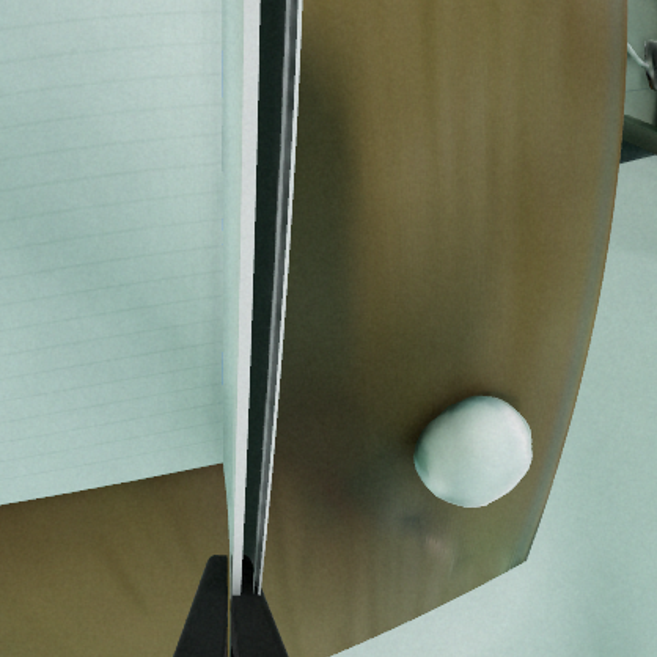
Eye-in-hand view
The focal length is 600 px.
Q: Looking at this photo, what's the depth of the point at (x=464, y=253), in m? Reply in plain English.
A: The camera sees the point at (x=464, y=253) at a depth of 0.278 m.
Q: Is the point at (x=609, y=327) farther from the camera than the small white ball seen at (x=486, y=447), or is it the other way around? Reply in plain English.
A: Comparing how far the point at (x=609, y=327) and the small white ball seen at (x=486, y=447) are from the camera, the farther is the point at (x=609, y=327).
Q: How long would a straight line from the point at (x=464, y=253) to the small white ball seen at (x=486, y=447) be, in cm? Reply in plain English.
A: The distance separating the point at (x=464, y=253) and the small white ball seen at (x=486, y=447) is roughly 10.2 cm.
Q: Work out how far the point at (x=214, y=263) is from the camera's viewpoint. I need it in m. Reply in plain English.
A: Looking through the camera, the point at (x=214, y=263) is about 0.219 m away.
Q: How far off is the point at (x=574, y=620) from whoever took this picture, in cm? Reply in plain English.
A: Seen from the camera, the point at (x=574, y=620) lies at a depth of 47.0 cm.
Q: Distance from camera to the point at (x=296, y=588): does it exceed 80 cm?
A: No
